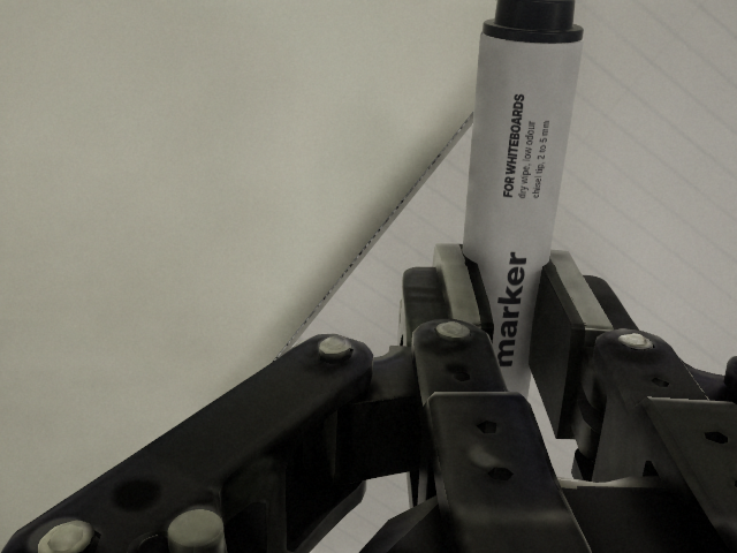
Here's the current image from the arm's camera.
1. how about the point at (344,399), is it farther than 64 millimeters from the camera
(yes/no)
Yes
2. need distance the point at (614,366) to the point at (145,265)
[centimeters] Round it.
15 centimeters
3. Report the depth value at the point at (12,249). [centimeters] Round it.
22 centimeters
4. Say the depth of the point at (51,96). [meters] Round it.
0.21 meters
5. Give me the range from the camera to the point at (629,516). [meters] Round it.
0.09 meters
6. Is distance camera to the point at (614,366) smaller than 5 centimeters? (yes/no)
No
